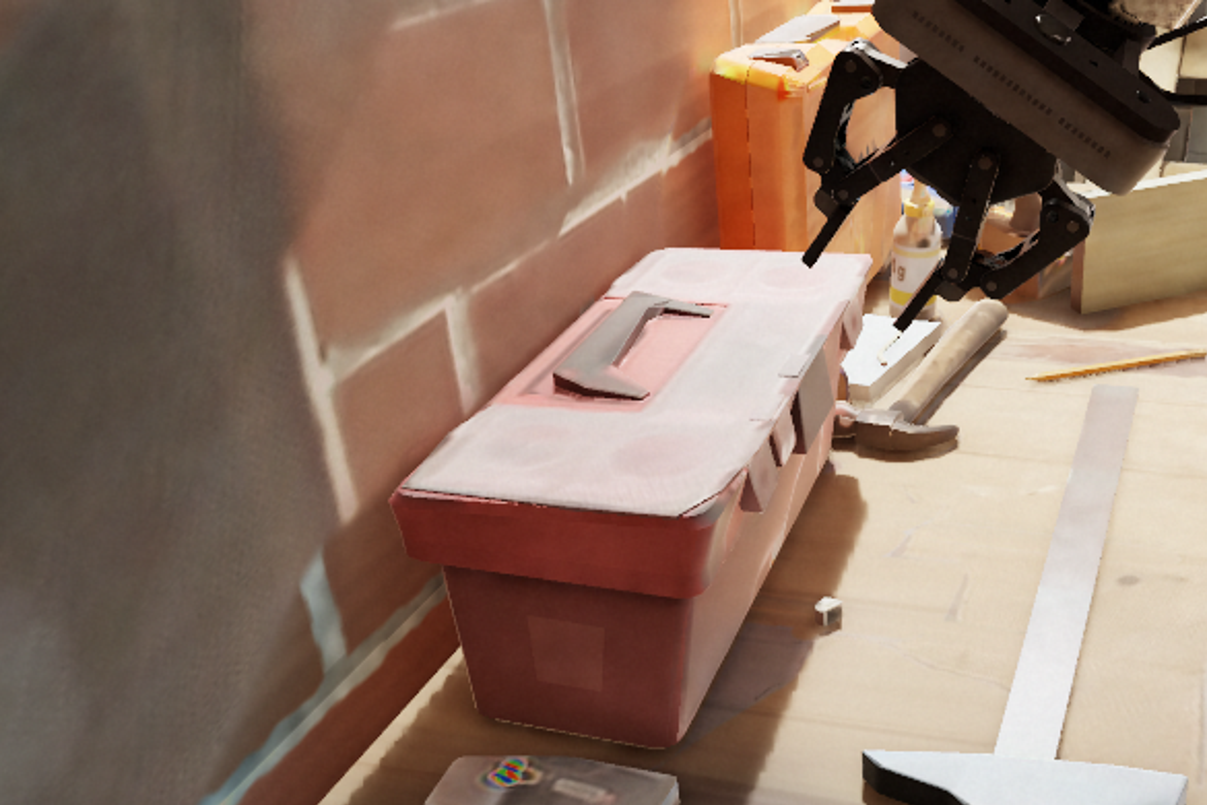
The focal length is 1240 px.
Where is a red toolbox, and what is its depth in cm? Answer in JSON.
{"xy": [630, 591], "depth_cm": 62.9}
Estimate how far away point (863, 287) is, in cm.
88.0
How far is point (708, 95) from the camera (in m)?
1.02
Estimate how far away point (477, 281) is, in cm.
73.2
